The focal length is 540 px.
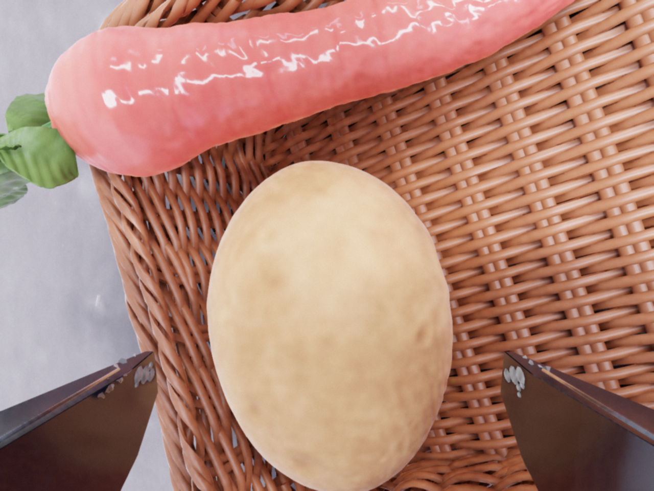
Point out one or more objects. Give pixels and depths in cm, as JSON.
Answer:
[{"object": "yellowish-brown oval produce", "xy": [290, 293], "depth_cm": 12.5}, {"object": "red carrot", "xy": [149, 113], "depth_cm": 13.6}]

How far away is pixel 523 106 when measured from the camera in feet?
0.50

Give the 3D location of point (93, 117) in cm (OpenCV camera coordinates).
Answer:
(-5.9, -3.2, 13.5)

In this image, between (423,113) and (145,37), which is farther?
(423,113)

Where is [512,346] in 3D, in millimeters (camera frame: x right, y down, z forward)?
(55, 30, 159)

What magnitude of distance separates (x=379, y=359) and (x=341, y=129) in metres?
0.09

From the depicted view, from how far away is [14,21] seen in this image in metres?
0.30

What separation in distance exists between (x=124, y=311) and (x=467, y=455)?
0.18 m

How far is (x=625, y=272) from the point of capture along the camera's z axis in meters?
0.14

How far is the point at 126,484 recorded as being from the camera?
28.6 cm

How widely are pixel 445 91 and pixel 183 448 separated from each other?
0.13 meters

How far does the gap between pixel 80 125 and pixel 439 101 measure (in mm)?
102

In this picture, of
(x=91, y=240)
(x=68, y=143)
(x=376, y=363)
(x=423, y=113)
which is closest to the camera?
(x=376, y=363)

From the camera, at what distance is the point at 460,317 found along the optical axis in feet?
0.55

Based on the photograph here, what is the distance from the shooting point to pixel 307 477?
0.457ft

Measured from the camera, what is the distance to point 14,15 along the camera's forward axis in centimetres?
29.7

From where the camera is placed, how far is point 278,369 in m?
0.13

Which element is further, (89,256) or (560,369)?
(89,256)
